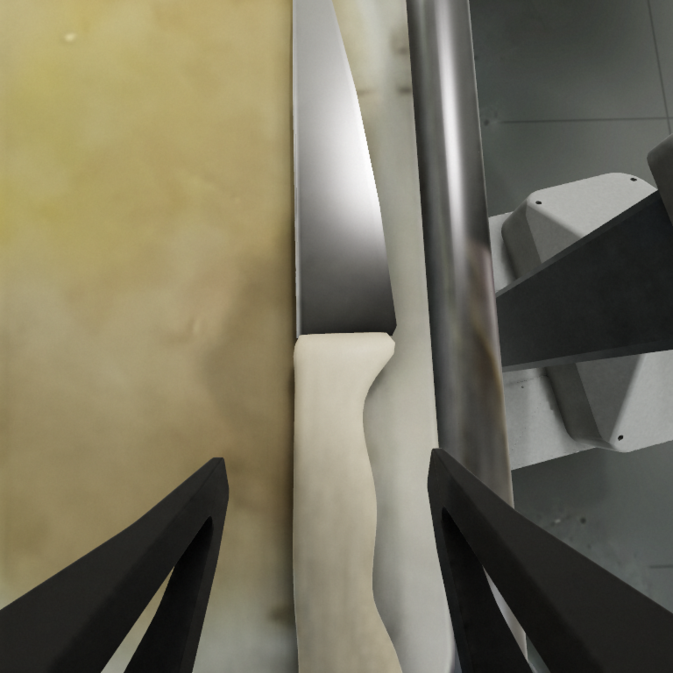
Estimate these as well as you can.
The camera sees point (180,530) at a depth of 80 millimeters.
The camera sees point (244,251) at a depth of 171 millimeters.
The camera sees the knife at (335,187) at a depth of 163 millimeters.
